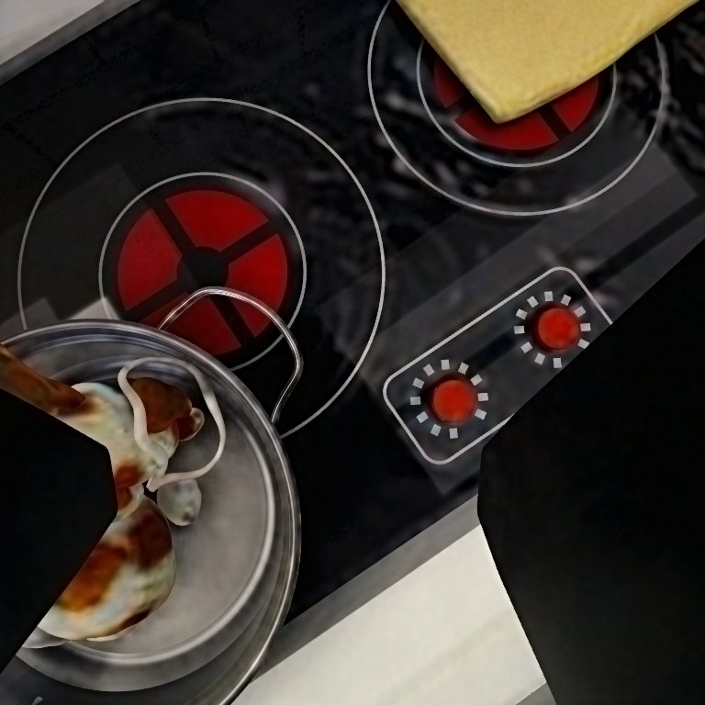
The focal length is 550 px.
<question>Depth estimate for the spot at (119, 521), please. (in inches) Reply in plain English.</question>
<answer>From the viewpoint of this photo, the spot at (119, 521) is 5.0 in away.</answer>
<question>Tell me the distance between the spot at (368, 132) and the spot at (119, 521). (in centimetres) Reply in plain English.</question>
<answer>The 3D distance between the spot at (368, 132) and the spot at (119, 521) comes to 12.8 cm.</answer>
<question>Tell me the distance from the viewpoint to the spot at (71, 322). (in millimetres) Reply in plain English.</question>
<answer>The distance from the camera to the spot at (71, 322) is 128 mm.</answer>
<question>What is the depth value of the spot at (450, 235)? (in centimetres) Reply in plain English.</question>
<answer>The range from the camera to the spot at (450, 235) is 16.2 cm.</answer>
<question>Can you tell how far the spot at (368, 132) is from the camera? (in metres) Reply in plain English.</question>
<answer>The spot at (368, 132) is at a depth of 0.166 m.</answer>
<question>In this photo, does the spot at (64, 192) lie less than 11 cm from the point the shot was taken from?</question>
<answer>Nope</answer>
